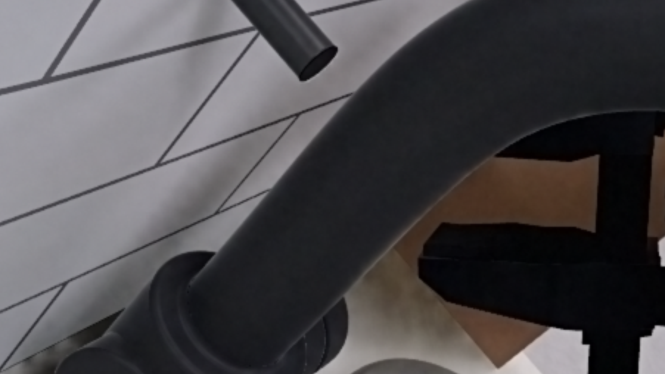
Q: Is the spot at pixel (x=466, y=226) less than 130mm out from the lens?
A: Nope
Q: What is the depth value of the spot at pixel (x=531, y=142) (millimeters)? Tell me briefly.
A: It's 235mm away.
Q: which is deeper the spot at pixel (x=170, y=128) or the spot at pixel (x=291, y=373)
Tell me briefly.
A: The spot at pixel (x=291, y=373) is more distant.
